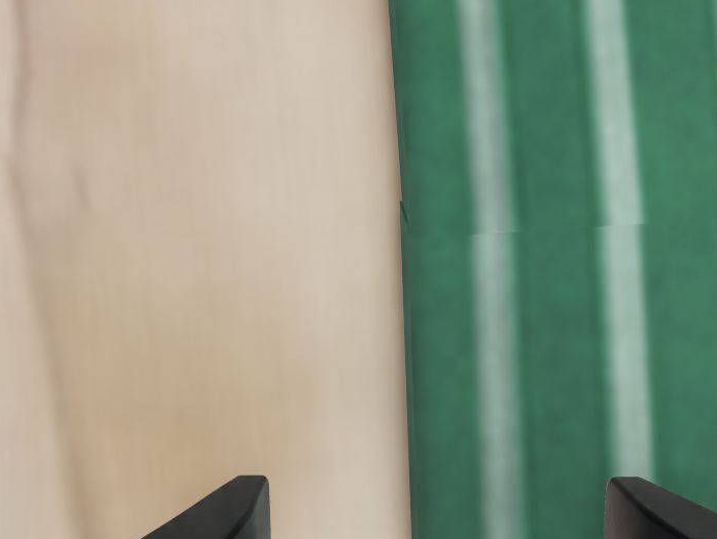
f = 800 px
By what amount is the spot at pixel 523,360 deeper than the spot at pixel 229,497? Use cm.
Approx. 5.9 centimetres
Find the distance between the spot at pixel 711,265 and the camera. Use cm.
Approx. 15.6 centimetres
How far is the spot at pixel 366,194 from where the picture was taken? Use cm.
Approx. 16.2 centimetres
